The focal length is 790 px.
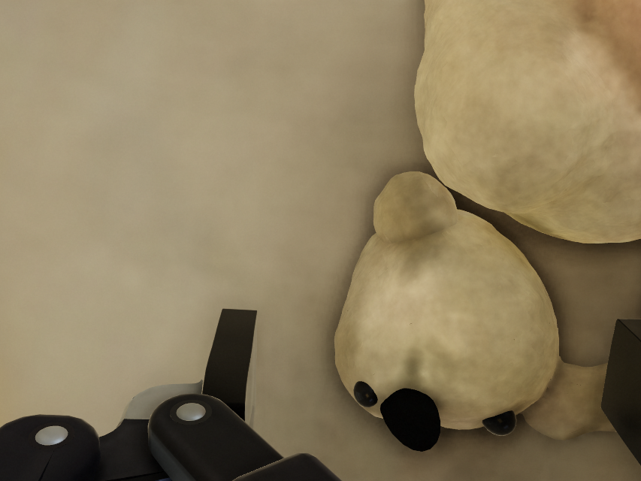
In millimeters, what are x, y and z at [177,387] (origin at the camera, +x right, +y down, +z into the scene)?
(-24, 24, 130)

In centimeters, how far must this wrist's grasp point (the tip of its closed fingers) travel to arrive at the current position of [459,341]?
0.7

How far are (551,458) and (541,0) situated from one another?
0.359 ft

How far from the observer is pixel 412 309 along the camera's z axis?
6.86 inches

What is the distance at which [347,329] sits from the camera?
184 mm

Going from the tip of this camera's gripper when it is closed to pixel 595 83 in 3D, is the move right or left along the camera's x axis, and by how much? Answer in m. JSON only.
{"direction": "right", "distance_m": 0.032}

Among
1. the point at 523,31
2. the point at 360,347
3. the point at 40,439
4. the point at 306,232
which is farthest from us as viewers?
the point at 306,232

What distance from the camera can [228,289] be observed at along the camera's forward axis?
0.208 meters

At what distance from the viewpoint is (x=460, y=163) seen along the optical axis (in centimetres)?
15.6

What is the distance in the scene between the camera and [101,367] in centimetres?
20.9

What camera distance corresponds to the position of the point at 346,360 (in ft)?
0.598

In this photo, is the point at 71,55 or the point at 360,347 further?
the point at 71,55

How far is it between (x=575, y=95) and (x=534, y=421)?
0.282 feet

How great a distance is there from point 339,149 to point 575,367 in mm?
83

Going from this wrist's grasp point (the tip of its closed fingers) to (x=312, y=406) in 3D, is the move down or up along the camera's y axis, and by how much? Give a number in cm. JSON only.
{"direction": "down", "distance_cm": 2.1}

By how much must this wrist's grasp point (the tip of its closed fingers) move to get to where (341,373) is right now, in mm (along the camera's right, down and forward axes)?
(-18, 10, 15)

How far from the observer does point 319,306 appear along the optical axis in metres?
0.206

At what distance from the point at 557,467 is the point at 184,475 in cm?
12.1

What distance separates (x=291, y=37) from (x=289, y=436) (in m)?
0.106

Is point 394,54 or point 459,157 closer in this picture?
point 459,157

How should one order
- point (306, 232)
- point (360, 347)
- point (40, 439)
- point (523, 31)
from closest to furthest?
point (40, 439) < point (523, 31) < point (360, 347) < point (306, 232)

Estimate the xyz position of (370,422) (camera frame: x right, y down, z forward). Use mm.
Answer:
(13, 46, 200)

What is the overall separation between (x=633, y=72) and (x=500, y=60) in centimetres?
3.1

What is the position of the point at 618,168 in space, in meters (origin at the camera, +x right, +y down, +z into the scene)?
(0.062, -0.015, 0.161)

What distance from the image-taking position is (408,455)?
0.198 m

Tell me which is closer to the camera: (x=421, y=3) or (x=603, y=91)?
(x=603, y=91)

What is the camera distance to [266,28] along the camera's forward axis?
213 mm
